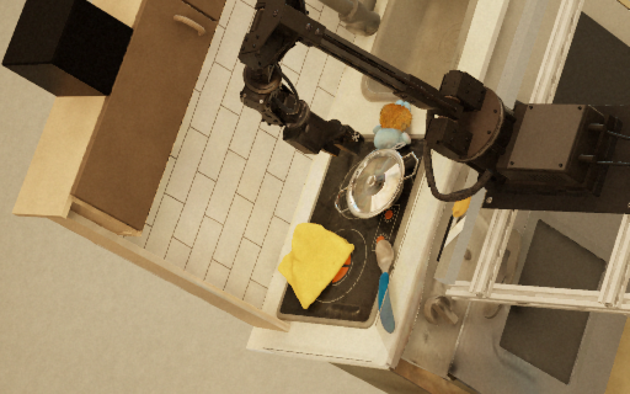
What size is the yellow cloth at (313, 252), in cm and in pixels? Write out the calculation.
True size: about 9.1 cm
Edge pixels: (291, 285), (329, 231)
Size in the image = sqrt((329 - 291)^2 + (285 - 231)^2) = 66 px
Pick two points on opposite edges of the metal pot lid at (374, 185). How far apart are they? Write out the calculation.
True size: about 8.2 cm
Edge pixels: (359, 209), (393, 158)
Size in the image = sqrt((393 - 359)^2 + (209 - 158)^2) = 61 px
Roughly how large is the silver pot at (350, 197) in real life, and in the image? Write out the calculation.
True size: about 10.1 cm
Edge pixels: (354, 214), (399, 154)
Size in the image = sqrt((399 - 354)^2 + (214 - 154)^2) = 75 px
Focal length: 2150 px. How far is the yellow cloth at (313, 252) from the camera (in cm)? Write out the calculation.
Depth = focal length * true size / size in the image = 2150 * 9.1 / 66 = 296.4 cm
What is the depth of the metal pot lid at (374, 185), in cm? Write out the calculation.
Depth = focal length * true size / size in the image = 2150 * 8.2 / 61 = 289.0 cm
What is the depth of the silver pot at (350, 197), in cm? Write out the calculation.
Depth = focal length * true size / size in the image = 2150 * 10.1 / 75 = 289.5 cm
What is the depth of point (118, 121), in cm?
269.1
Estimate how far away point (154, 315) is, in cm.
433.3
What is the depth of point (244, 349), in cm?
409.1
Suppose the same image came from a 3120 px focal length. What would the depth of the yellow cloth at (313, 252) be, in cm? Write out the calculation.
Depth = focal length * true size / size in the image = 3120 * 9.1 / 66 = 430.2 cm
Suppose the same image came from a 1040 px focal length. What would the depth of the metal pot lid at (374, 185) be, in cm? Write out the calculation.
Depth = focal length * true size / size in the image = 1040 * 8.2 / 61 = 139.8 cm
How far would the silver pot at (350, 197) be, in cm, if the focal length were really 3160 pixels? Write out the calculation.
Depth = focal length * true size / size in the image = 3160 * 10.1 / 75 = 425.5 cm
